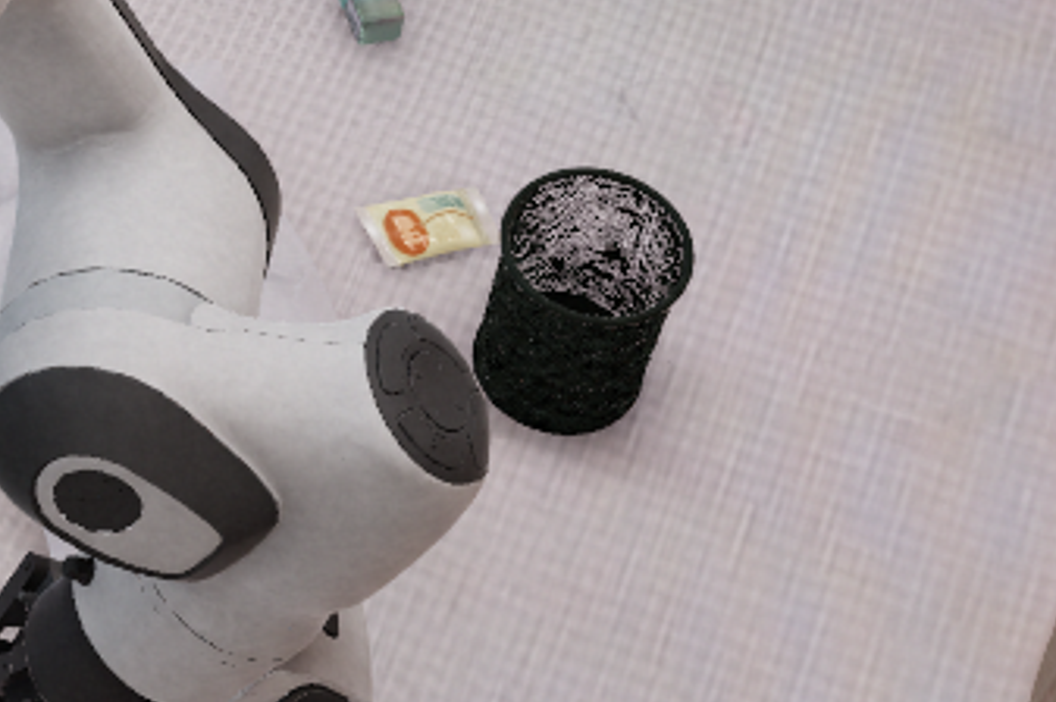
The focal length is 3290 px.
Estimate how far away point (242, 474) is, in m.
1.163
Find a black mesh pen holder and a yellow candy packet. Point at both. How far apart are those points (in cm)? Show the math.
Black mesh pen holder: at (562, 383), depth ≈ 158.3 cm
Yellow candy packet: at (418, 220), depth ≈ 162.4 cm
Gap across the image ≈ 10.5 cm
Depth gap = 162.4 − 158.3 = 4.1 cm
Distance = √(gap across the image² + depth gap²) = √(10.5² + 4.1²) = 11.3 cm
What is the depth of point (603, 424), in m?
1.573
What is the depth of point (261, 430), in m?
1.158
